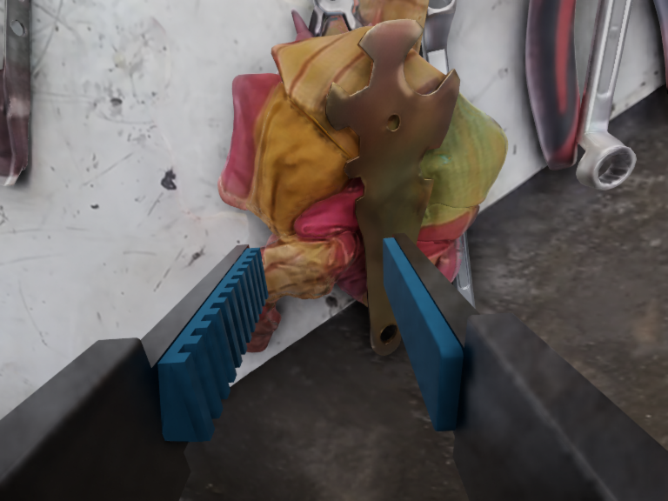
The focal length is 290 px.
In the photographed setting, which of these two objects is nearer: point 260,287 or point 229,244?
point 260,287

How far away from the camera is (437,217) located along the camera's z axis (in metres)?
0.141

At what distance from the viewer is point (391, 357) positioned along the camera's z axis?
19.1 cm

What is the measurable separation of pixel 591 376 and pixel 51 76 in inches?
14.41

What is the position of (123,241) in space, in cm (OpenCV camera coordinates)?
(-12.9, -0.6, 17.8)

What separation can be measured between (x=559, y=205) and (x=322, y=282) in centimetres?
14.3

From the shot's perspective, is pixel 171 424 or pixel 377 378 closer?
pixel 171 424

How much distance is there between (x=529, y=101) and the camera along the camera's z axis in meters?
0.151

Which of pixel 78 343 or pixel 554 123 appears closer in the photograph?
pixel 554 123

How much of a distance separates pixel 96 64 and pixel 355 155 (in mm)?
154

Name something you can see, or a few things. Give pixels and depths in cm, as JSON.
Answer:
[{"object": "gold flat wrench", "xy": [402, 199], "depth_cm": 13.2}, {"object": "large silver ring spanner", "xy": [604, 147], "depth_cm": 12.6}]

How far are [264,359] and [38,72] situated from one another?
20.7cm

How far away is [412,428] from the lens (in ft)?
0.662

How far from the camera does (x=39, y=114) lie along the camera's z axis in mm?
164

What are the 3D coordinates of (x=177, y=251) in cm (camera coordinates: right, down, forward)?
(-9.6, 0.1, 17.7)

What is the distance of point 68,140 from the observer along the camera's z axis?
0.166 metres

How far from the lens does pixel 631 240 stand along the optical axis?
0.550ft

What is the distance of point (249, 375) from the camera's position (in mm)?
199
